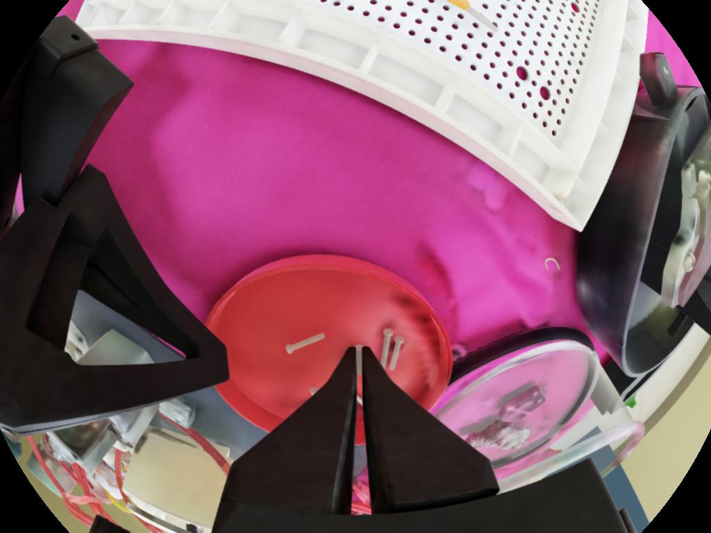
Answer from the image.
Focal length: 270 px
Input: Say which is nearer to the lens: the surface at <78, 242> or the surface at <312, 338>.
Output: surface at <78, 242>
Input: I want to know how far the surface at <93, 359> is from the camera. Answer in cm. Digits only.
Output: 8.8
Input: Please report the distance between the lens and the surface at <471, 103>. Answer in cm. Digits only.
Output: 7.0
